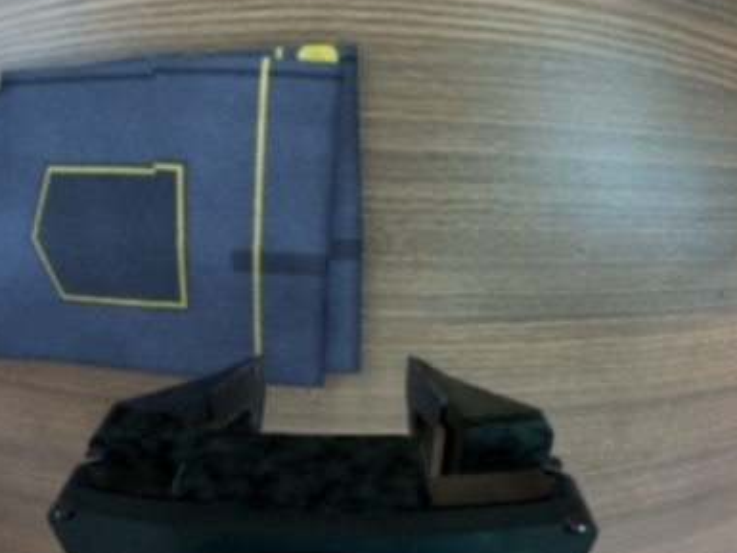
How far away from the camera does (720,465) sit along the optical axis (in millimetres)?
286

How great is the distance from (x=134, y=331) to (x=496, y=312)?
168 millimetres

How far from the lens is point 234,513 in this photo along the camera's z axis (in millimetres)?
80

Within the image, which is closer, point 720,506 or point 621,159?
point 621,159

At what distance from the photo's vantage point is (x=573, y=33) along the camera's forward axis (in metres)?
0.18

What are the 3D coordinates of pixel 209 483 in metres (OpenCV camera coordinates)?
(-0.028, 0.037, 0.084)

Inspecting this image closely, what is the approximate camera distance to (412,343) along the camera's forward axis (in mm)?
237

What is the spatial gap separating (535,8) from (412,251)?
115mm

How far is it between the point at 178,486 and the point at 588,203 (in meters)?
0.20

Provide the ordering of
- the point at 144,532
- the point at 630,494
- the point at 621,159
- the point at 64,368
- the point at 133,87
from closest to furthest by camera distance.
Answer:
the point at 144,532 → the point at 133,87 → the point at 621,159 → the point at 64,368 → the point at 630,494

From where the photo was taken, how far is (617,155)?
205 mm

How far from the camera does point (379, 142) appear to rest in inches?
7.92

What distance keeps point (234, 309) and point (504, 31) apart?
0.533ft

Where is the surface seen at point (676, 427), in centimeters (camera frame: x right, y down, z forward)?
(18.8, 9.5, 26.7)

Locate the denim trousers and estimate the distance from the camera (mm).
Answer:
(134, 253), 206 mm

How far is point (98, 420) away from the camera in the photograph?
0.25 m

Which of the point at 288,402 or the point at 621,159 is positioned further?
the point at 288,402

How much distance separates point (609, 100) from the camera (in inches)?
7.69
